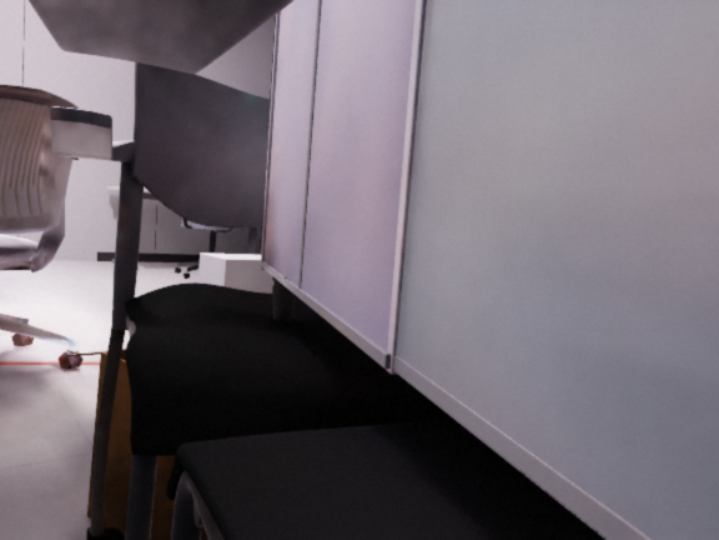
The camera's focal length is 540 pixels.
Out of the point at (x=356, y=319) and the point at (x=332, y=38), closest to the camera is the point at (x=356, y=319).
Comparing the point at (x=338, y=89) and the point at (x=511, y=301), the more distant object is the point at (x=338, y=89).
Looking through the camera, the point at (x=517, y=209) is about 8 in away.
